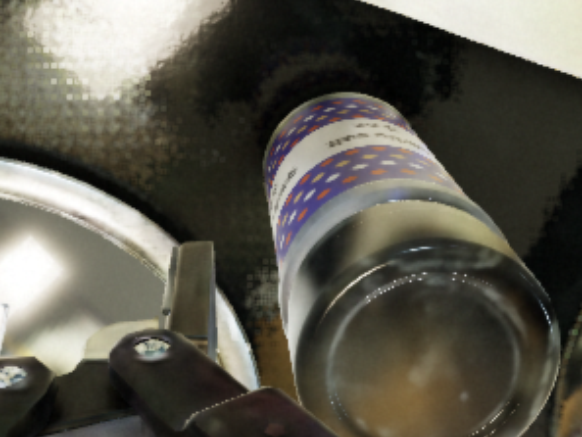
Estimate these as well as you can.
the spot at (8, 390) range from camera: 106 millimeters
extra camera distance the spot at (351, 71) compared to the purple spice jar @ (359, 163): 62 millimeters
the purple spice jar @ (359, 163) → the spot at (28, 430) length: 91 millimeters
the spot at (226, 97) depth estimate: 234 millimeters
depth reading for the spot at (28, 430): 103 millimeters
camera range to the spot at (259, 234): 250 millimeters
